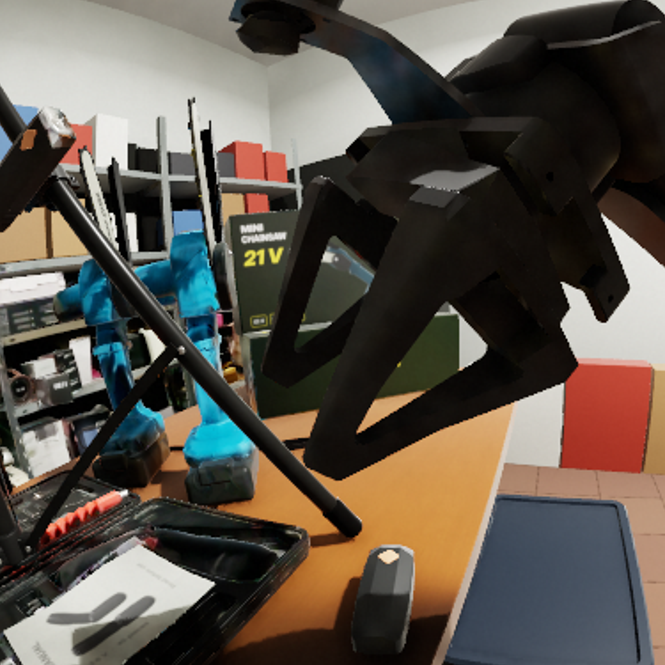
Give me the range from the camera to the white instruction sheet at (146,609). 21.3 centimetres.
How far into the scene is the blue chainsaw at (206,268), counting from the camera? 39.5 centimetres.
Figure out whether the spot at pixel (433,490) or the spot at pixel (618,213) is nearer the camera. The spot at pixel (618,213).
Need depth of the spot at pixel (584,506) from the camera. 97.8 centimetres.
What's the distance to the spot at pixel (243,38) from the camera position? 9.4 centimetres.
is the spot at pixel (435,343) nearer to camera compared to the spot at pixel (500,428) No.
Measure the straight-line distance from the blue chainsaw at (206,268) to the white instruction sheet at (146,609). 29.3 centimetres.
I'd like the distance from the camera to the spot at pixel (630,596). 59.5 centimetres.
